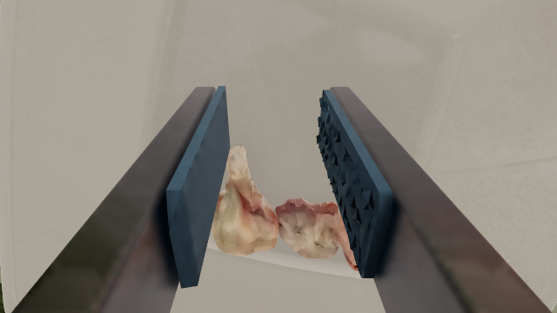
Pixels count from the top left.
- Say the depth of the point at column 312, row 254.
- 147 mm
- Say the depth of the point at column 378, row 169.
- 50 mm
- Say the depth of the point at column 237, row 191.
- 134 mm
